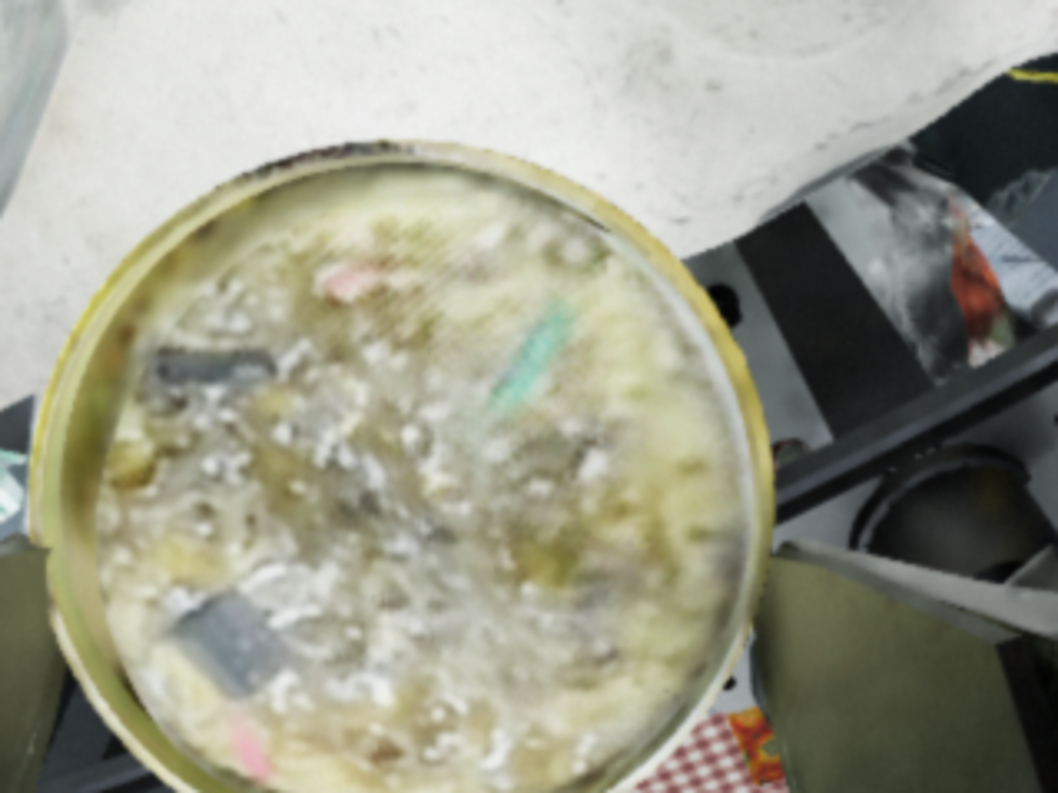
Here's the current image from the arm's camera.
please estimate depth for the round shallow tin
5.1 inches

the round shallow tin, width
3.2 inches

